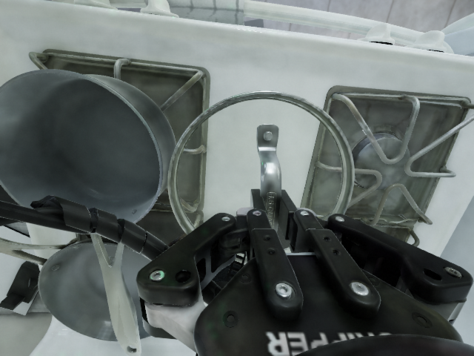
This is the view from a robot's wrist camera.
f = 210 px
Q: Forward gap along the gripper's pointing direction between gripper tips and the oven door handle at (354, 27)?
A: About 29.7 centimetres.
Q: quick check: the oven door handle at (354, 27) left or right of the tool tip
A: Right.
Q: Horizontal alignment with the grate at (335, 95) requires moving which way, left or right?
A: Right.
